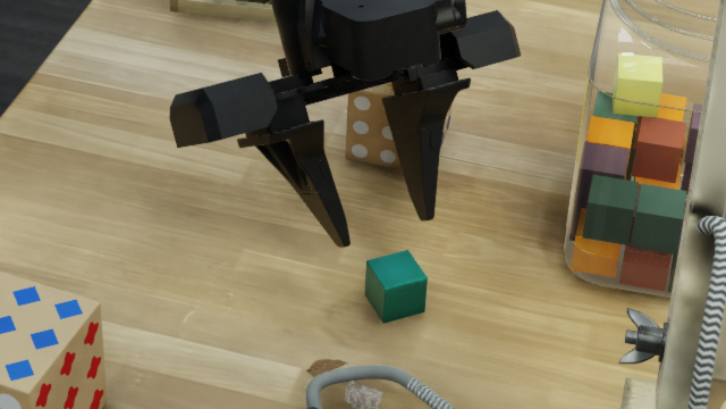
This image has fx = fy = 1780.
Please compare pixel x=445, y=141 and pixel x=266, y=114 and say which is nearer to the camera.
Pixel x=266, y=114
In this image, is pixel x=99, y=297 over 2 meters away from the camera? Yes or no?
No
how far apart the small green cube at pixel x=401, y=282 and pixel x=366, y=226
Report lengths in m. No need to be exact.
0.08 meters
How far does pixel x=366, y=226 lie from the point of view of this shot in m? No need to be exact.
1.03 meters
